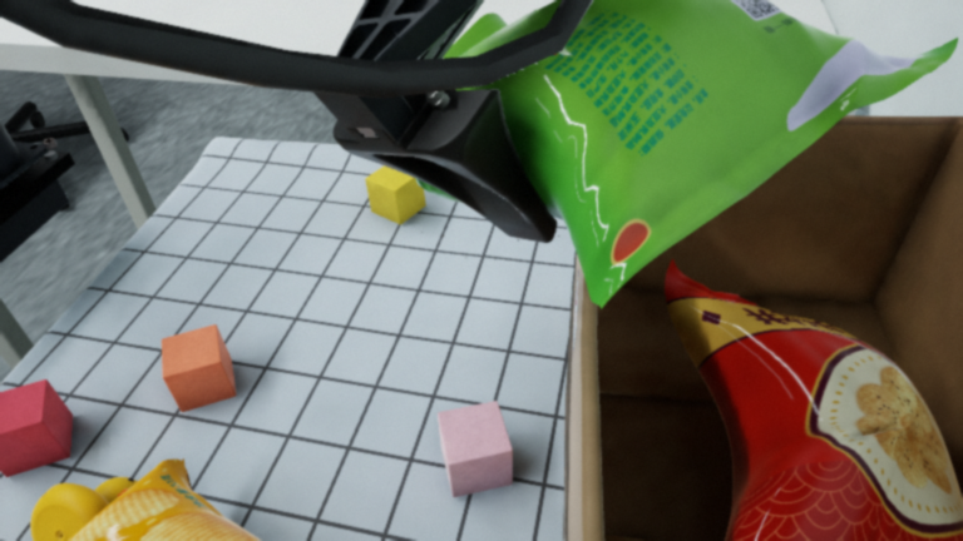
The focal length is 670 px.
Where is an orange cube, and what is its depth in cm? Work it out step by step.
Position in the image: (192, 371)
Edge pixels: (186, 331), (207, 404)
Size in the image = √((207 - 186)² + (404 - 331)²) = 76 px
True size ≈ 4.9 cm
Depth = focal length × true size / size in the image = 670 × 4.9 / 76 = 43.2 cm
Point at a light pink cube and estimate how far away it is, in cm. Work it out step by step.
Position in the image: (480, 451)
Edge pixels: (467, 406), (486, 490)
Size in the image = √((486 - 467)² + (490 - 406)²) = 86 px
True size ≈ 4.8 cm
Depth = focal length × true size / size in the image = 670 × 4.8 / 86 = 37.4 cm
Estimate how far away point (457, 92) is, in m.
0.181
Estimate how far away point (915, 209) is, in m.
0.415
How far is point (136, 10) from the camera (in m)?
0.801
